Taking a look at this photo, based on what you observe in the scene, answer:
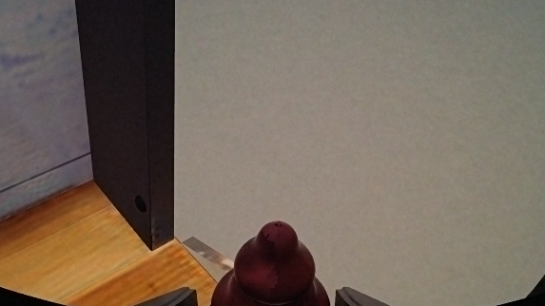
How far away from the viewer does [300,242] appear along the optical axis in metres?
0.12

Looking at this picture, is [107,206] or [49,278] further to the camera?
[107,206]

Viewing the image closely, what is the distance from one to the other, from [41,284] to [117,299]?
0.03 m

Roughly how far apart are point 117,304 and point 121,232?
0.03 metres

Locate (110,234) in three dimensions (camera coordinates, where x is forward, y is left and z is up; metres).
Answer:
(0.269, 0.061, -0.031)

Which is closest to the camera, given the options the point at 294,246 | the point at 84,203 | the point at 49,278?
the point at 294,246

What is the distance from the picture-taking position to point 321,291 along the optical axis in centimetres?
12.8

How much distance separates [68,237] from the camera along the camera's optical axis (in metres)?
0.27

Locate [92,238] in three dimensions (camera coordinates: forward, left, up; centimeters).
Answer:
(26.7, 6.7, -3.2)

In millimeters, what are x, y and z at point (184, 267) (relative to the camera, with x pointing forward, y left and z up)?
(261, 32, -42)

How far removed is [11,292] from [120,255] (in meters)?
0.25

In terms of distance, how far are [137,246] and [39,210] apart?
0.04m

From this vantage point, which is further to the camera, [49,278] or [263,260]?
[49,278]

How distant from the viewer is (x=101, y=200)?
0.921ft

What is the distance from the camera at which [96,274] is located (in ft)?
0.84

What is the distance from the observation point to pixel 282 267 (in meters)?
0.12

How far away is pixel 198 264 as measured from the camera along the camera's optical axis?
0.26 meters

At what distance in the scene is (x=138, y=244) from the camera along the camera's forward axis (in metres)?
0.27

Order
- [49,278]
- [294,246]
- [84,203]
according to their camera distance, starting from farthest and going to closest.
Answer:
[84,203]
[49,278]
[294,246]

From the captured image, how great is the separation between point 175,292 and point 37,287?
0.14 meters

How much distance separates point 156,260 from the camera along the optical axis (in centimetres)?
26.2

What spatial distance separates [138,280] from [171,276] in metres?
0.01
